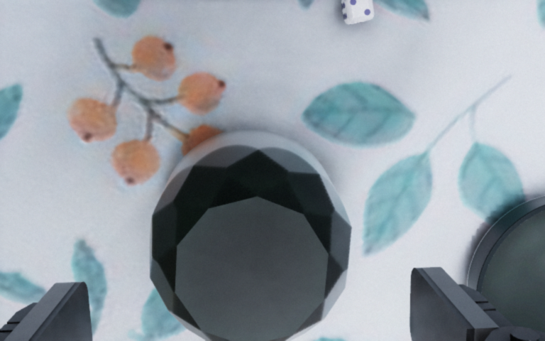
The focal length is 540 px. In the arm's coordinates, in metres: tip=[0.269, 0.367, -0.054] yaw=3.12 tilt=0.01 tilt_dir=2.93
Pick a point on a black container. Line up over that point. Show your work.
Black container: at (250, 236)
Going straight down, the gripper lands at: (250, 269)
Error right in the picture ≈ 0.000 m
Error up in the picture ≈ 0.011 m
Picture right, in the arm's axes = (cos(yaw), sin(yaw)) = (cos(3.12), sin(3.12)) = (-1.000, 0.022)
Picture up, in the arm's axes = (-sin(yaw), cos(yaw)) = (-0.022, -1.000)
Move = error right × picture right + error up × picture up = 0.000 × (-1.000, 0.022) + 0.011 × (-0.022, -1.000) = (0.000, -0.011) m
Target = tip + move = (0.269, 0.367) + (0.000, -0.011) = (0.269, 0.356) m
Distance to move = √(0.000² + (-0.011)²) = 0.011 m
Lined up to begin with (within 0.02 m)? 0.011 < 0.02, so yes
